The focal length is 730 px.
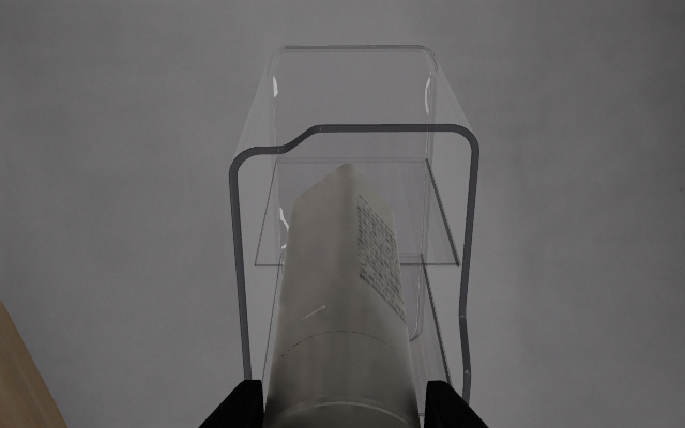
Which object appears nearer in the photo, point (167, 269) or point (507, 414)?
point (167, 269)

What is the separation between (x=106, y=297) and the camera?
305 millimetres

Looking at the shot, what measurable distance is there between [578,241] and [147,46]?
7.16 inches

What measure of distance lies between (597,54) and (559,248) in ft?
0.26

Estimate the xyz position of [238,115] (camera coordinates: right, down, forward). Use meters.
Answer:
(-0.038, -0.036, 0.270)

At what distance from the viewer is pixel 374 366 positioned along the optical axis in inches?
4.30

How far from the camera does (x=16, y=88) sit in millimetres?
265

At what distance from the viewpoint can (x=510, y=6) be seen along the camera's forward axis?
253 mm

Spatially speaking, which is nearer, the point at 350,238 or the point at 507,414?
the point at 350,238

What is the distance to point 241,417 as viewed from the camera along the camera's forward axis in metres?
0.10

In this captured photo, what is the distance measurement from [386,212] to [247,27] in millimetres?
112

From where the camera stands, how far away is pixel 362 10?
254mm

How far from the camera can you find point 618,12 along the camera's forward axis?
0.835 ft

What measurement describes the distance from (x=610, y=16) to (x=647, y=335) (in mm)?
140

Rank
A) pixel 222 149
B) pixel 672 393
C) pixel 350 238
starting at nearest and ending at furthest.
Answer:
1. pixel 350 238
2. pixel 222 149
3. pixel 672 393

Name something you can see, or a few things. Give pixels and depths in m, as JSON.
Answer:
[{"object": "white glue stick", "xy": [338, 255], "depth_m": 0.137}]

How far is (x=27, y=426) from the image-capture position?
36.4 centimetres

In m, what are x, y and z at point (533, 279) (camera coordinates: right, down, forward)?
(0.079, 0.027, 0.303)
